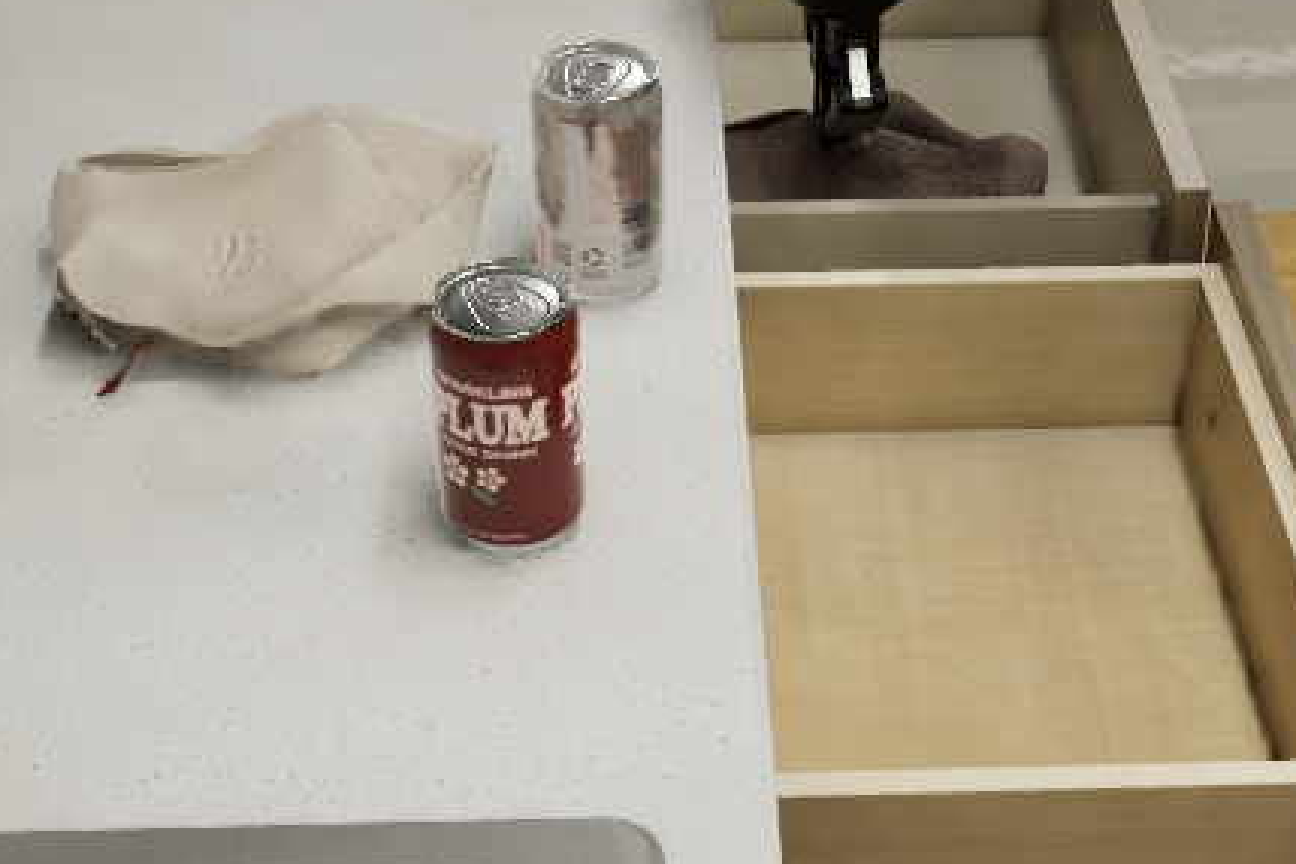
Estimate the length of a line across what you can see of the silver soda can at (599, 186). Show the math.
Physical span ≈ 11.6 cm
Opposite edges: (592, 39), (605, 301)
Span in pixels = √((605 − 592)² + (301 − 39)²) = 262 px
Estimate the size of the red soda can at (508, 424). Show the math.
Physical span ≈ 11.4 cm
Opposite edges: (500, 257), (514, 549)
Span in pixels = √((514 − 500)² + (549 − 257)²) = 292 px
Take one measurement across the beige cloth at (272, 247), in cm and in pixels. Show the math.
Physical span ≈ 18.9 cm
Opposite edges: (54, 293), (482, 205)
Span in pixels = √((482 − 54)² + (293 − 205)²) = 437 px
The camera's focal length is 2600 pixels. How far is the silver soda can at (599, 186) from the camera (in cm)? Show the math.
Distance = focal length × physical span ÷ span in pixels = 2600 × 11.6 ÷ 262 = 115.1 cm
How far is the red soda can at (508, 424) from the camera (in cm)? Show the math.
Distance = focal length × physical span ÷ span in pixels = 2600 × 11.4 ÷ 292 = 101.5 cm
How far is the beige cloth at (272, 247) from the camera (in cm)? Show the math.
Distance = focal length × physical span ÷ span in pixels = 2600 × 18.9 ÷ 437 = 112.4 cm
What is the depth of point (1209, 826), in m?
1.016
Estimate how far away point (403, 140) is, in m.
1.222
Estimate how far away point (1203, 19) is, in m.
3.193
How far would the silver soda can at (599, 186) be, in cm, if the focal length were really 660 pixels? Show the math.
Distance = focal length × physical span ÷ span in pixels = 660 × 11.6 ÷ 262 = 29.2 cm
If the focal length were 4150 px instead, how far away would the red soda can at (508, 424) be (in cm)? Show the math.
Distance = focal length × physical span ÷ span in pixels = 4150 × 11.4 ÷ 292 = 162.0 cm
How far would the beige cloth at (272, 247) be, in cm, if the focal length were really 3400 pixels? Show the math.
Distance = focal length × physical span ÷ span in pixels = 3400 × 18.9 ÷ 437 = 147.0 cm
